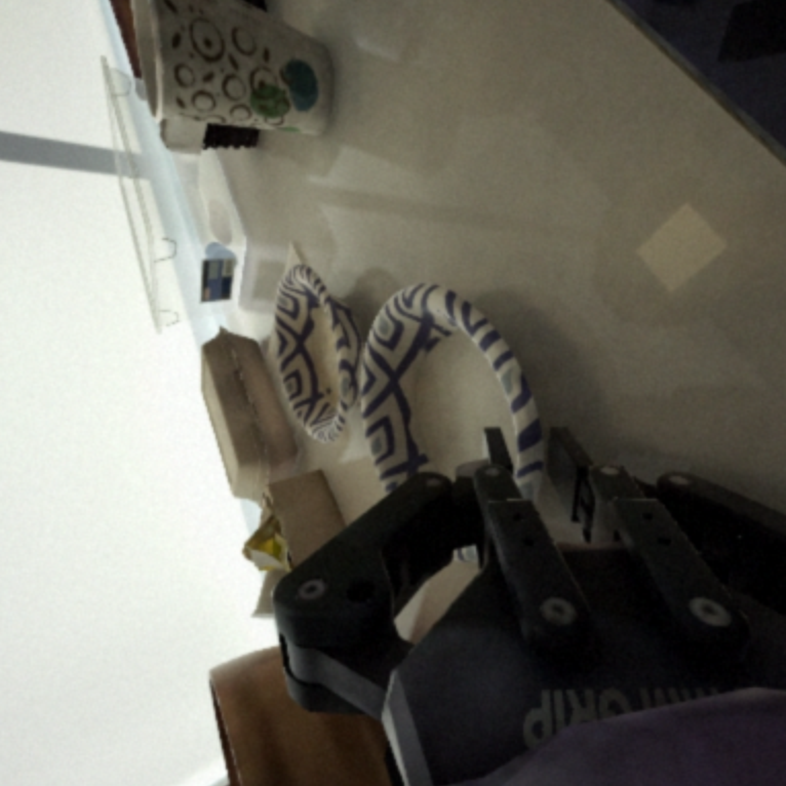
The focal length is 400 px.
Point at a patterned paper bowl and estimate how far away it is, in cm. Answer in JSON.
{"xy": [331, 343], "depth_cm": 37.5}
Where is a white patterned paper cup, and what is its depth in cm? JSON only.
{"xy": [228, 66], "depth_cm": 25.3}
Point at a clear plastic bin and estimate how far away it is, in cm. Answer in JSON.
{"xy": [189, 204], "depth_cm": 51.2}
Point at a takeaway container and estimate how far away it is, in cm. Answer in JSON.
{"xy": [265, 436], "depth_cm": 48.5}
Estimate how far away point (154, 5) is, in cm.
22.0
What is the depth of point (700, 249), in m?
0.13
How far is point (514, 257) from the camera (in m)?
0.20
